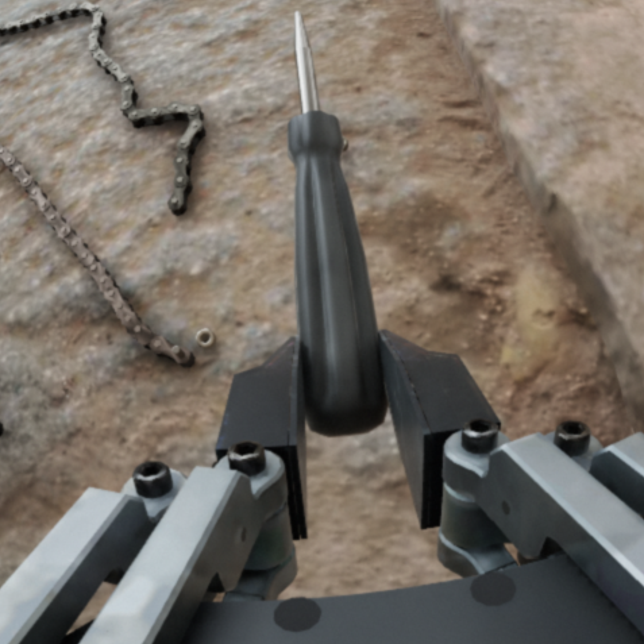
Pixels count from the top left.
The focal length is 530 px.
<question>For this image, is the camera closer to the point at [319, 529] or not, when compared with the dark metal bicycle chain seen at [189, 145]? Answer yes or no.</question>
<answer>yes</answer>
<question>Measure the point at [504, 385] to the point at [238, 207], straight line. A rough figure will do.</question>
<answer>6 inches</answer>
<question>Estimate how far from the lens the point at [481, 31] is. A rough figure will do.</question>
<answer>10 inches</answer>
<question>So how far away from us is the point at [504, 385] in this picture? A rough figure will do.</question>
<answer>9 inches</answer>
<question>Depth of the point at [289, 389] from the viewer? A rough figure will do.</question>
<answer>4 inches</answer>
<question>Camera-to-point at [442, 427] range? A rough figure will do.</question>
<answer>3 inches</answer>
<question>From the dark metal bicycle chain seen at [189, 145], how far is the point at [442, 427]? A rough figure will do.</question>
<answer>9 inches</answer>
